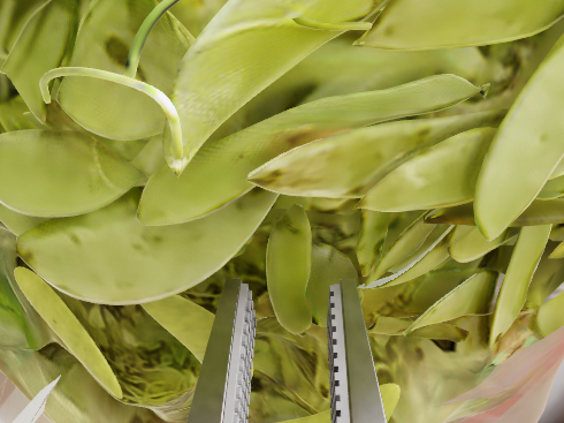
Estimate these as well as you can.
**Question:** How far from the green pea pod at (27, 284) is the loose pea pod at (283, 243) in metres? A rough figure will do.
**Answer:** 0.15 m

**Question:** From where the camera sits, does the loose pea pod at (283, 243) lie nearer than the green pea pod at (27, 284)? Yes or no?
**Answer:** Yes

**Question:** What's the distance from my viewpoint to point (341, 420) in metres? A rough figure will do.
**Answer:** 0.08 m

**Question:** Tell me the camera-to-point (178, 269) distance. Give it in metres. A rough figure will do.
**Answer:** 0.10 m

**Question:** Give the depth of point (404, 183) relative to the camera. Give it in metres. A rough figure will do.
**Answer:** 0.08 m

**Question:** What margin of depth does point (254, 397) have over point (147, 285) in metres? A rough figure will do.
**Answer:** 0.10 m

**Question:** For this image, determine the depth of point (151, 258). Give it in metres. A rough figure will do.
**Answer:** 0.10 m

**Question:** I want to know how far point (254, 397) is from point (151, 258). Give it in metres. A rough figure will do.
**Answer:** 0.14 m

